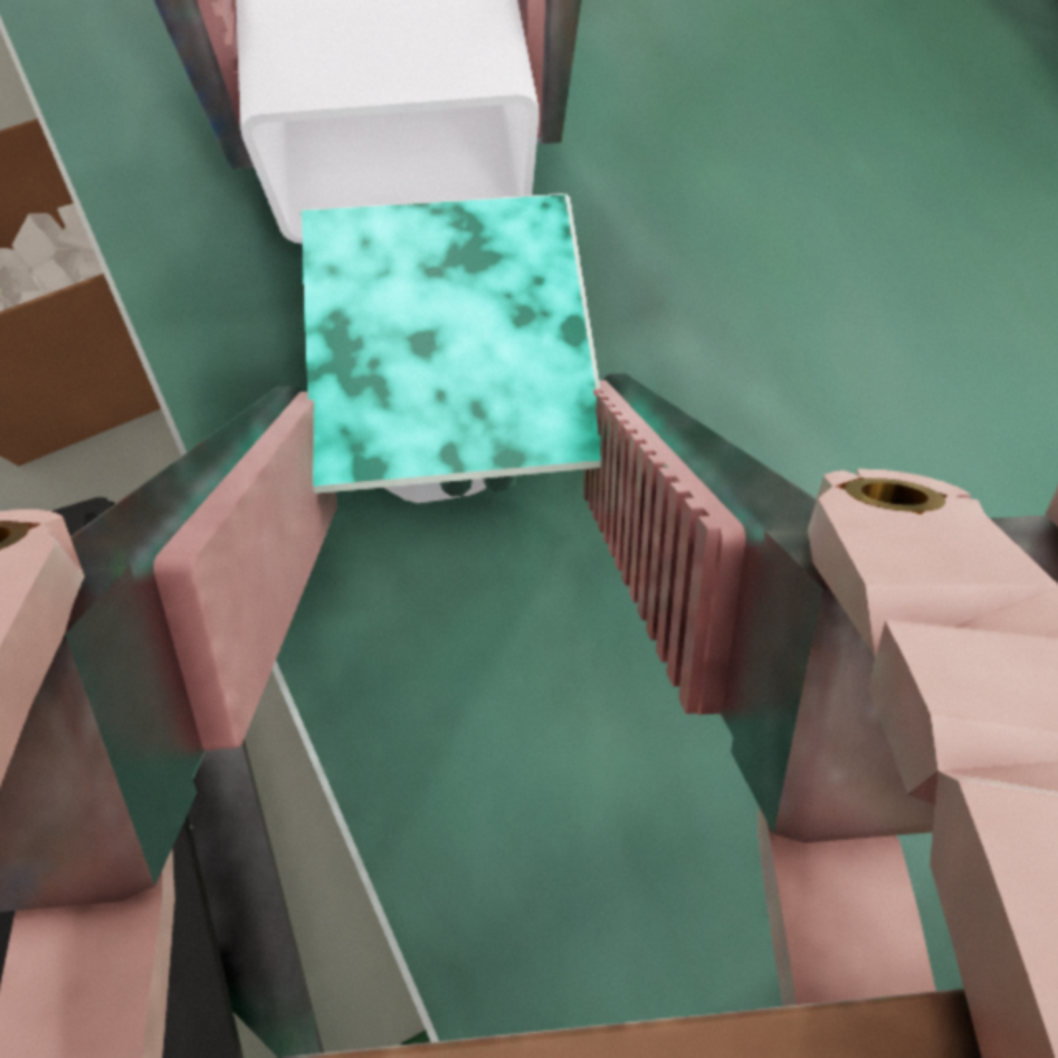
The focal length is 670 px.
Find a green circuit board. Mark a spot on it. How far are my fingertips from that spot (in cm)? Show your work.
Where the fingertips would meet: at (458, 443), depth: about 10.8 cm
Green circuit board: at (468, 305), depth: about 10.2 cm
Forward = object depth - fingertip depth = 10.2 - 10.8 = -0.6 cm
Right of the fingertips: about 0.2 cm
Down from the fingertips: about -2.0 cm
Distance = sqrt(forward^2 + right^2 + down^2) = sqrt((-0.6)^2 + 0.2^2 + (-2.0)^2) = 2.1 cm
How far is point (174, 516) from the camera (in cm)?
5.8
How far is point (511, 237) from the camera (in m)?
0.106
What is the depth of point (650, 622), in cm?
7.4
